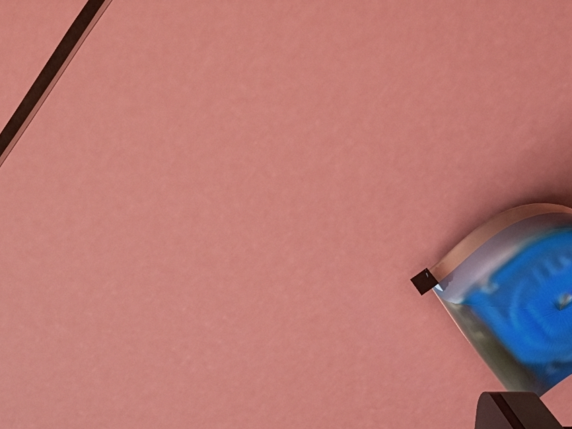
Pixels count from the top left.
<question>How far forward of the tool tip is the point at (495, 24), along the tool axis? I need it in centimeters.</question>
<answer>Approx. 14.7 centimeters</answer>
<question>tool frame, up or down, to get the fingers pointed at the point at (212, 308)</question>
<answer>Down</answer>
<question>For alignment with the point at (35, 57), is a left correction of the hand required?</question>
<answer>Yep</answer>
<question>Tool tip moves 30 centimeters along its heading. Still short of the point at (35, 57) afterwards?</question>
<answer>Nope</answer>
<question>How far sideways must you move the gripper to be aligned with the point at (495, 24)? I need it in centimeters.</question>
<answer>Right: 9.0 centimeters</answer>
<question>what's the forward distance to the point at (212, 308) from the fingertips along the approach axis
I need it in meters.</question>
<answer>Approx. 0.149 meters</answer>
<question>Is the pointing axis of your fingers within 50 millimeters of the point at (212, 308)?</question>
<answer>Yep</answer>
